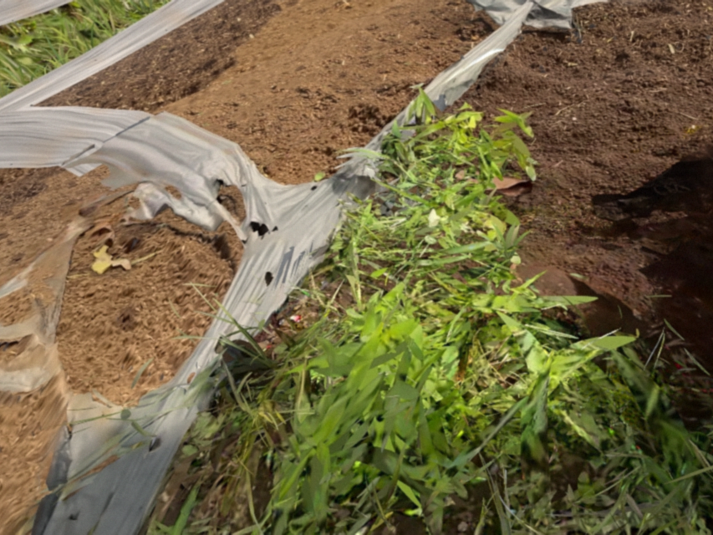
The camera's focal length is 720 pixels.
Measured from the camera, the green weed at (375, 156) is 69.0 cm away.
Comparing point (369, 55) with the leafy weed at (455, 135), the nearer to the camera is the leafy weed at (455, 135).
The camera is separated from point (327, 80) by 95.7 cm.
The distance from the leafy weed at (455, 135) to the green weed at (375, 156) is 8.2 cm.
Along the camera's viewing axis, point (180, 375) is 55.1 cm out.
Comparing point (429, 201) with point (706, 367), the object at greater depth is point (429, 201).
The camera is separated from point (201, 135) by 85.1 cm.
Along the camera's viewing axis, point (261, 483) is 47.9 cm out.
